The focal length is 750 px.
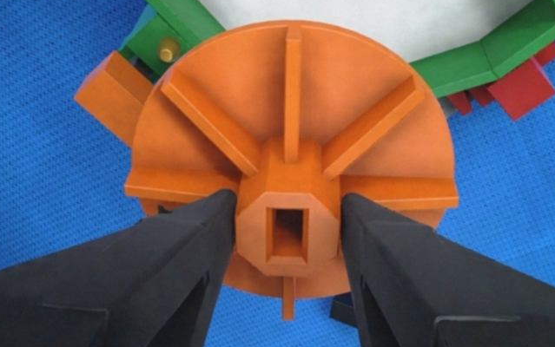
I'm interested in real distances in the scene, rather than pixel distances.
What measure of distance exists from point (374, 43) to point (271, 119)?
2.9cm

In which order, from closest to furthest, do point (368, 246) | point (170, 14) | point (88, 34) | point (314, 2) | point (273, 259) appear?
point (368, 246) → point (273, 259) → point (170, 14) → point (314, 2) → point (88, 34)

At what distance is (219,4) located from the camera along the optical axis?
0.25 metres

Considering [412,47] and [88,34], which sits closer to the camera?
[412,47]

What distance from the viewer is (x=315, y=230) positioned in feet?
0.52

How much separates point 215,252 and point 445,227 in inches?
8.69

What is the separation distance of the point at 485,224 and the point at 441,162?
185 mm

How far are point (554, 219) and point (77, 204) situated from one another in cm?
22.0

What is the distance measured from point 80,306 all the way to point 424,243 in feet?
0.19

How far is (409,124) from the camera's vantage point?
16.9 cm

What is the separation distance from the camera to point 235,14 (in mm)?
253

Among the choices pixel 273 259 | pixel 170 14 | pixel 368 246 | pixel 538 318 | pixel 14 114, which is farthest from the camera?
pixel 14 114

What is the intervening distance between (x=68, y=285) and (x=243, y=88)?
77 mm

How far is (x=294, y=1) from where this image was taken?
24.9 centimetres

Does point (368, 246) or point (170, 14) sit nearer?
point (368, 246)

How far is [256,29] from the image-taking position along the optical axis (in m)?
0.16

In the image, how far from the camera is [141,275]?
4.14 inches

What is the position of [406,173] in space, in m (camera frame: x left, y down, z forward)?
(-0.030, 0.000, 0.176)

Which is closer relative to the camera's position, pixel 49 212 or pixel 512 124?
pixel 512 124

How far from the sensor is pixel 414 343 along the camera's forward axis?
0.330 feet

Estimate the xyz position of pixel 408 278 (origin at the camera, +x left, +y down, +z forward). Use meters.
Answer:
(-0.018, 0.015, 0.106)

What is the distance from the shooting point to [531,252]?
35.4 centimetres

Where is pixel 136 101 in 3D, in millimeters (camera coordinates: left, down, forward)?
(41, -21, 219)
